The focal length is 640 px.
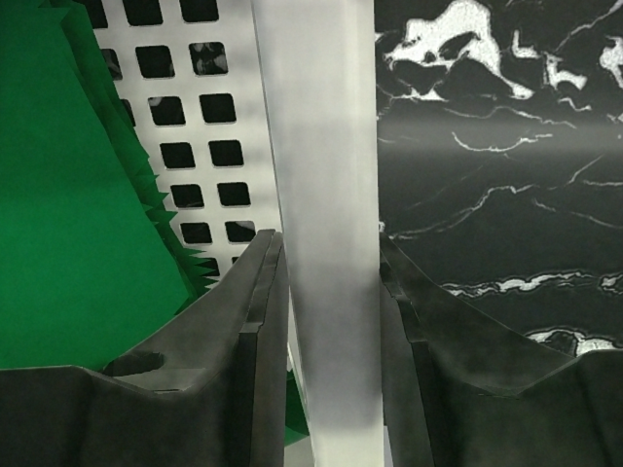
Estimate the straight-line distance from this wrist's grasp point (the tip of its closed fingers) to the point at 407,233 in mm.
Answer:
155

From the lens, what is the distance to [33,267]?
21.6 centimetres

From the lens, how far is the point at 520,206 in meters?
0.281

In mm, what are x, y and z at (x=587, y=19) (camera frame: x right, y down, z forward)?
(100, -77, 230)

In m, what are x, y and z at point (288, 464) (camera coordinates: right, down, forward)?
(-0.012, 0.116, 0.321)

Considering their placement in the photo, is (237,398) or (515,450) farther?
(237,398)

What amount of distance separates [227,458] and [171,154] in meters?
0.210

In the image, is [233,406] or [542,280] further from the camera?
[542,280]

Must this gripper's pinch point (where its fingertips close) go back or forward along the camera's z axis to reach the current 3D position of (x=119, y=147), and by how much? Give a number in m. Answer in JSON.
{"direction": "forward", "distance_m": 0.074}

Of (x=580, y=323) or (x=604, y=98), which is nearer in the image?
(x=604, y=98)

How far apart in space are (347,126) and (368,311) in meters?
0.039

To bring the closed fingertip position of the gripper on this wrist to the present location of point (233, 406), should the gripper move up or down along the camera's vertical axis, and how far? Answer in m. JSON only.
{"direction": "down", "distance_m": 0.024}

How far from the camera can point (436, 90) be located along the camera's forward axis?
25.0 centimetres

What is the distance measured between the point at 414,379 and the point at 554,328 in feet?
0.872

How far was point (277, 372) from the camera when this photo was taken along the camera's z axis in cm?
11.8

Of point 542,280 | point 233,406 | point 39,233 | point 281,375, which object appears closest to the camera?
point 233,406

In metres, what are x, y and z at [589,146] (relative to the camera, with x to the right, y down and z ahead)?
(0.114, -0.036, 0.261)

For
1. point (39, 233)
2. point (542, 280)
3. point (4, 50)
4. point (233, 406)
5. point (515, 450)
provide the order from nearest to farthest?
point (515, 450) → point (233, 406) → point (4, 50) → point (39, 233) → point (542, 280)

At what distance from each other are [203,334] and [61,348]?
17.6cm

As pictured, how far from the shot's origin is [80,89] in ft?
0.607

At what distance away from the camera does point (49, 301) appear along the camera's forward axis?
0.745ft

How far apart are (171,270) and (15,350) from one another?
0.225ft

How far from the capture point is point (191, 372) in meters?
0.070

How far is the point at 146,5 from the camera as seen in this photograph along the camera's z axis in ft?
0.770

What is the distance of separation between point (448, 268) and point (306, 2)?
235 millimetres

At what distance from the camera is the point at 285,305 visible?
13.8 cm

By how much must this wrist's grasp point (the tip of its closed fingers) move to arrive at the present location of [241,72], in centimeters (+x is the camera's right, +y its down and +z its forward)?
(-2.9, -5.7, 9.1)
